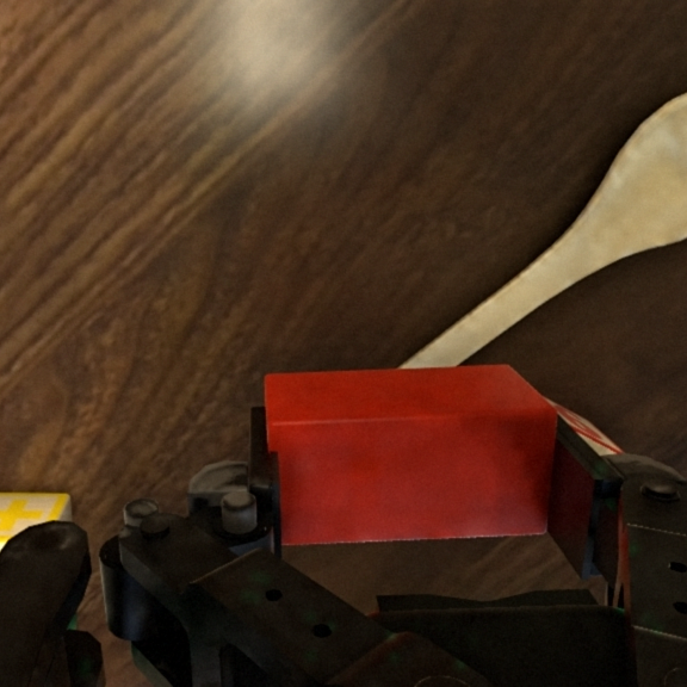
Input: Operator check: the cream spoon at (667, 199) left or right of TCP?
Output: right
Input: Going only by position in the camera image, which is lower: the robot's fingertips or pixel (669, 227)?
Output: the robot's fingertips
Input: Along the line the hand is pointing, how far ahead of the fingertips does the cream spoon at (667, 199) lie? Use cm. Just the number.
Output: 4.8
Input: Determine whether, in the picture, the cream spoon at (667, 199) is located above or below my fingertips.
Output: above
